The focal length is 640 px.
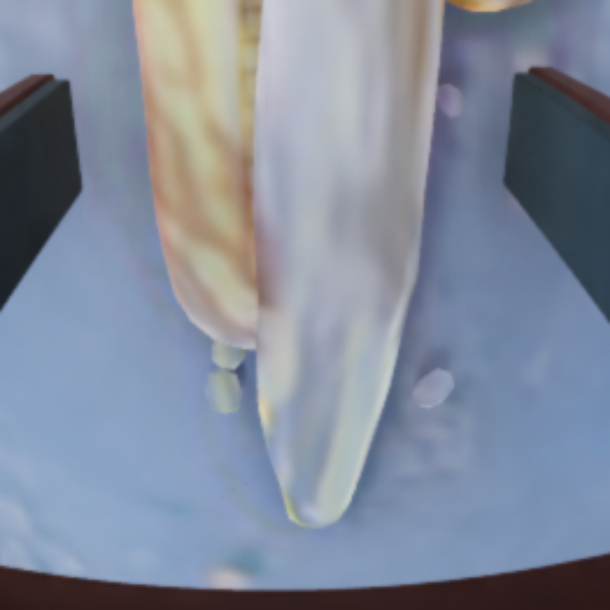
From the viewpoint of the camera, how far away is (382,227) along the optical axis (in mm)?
85

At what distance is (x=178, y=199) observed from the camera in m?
0.09

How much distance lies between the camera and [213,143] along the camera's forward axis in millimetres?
88

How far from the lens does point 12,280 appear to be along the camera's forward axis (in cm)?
7.5

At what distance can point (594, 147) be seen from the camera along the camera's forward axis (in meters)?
0.07

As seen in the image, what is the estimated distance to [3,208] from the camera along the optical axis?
0.07 m
